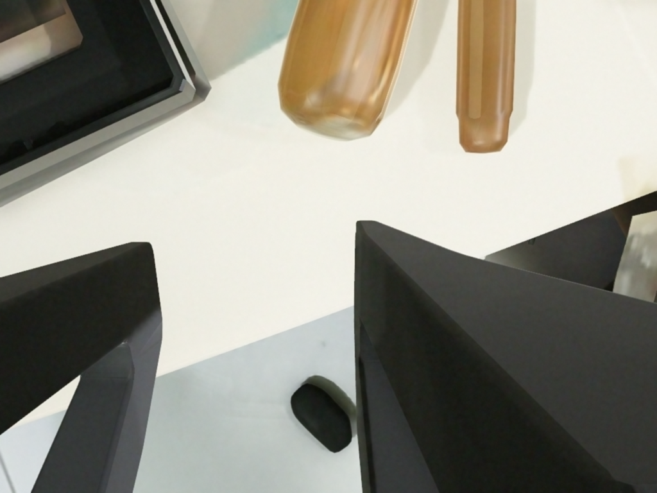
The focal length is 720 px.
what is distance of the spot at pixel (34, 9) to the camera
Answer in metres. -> 0.141
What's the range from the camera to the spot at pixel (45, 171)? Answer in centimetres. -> 16.9
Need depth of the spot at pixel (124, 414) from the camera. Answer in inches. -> 3.2
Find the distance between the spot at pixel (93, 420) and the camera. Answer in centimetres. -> 8.0
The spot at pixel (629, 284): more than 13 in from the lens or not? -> no
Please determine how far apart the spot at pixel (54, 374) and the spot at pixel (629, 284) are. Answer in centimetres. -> 18.1
